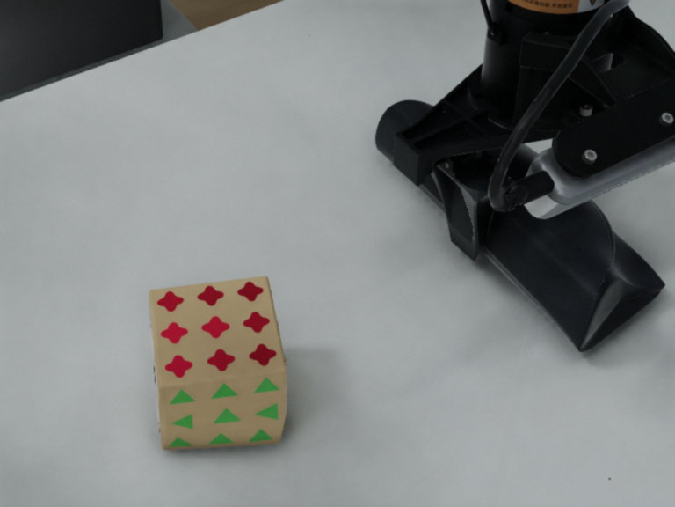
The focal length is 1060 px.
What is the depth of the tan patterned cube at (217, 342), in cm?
48.8
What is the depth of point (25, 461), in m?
0.492
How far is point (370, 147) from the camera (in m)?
0.649
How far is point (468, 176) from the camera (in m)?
0.519
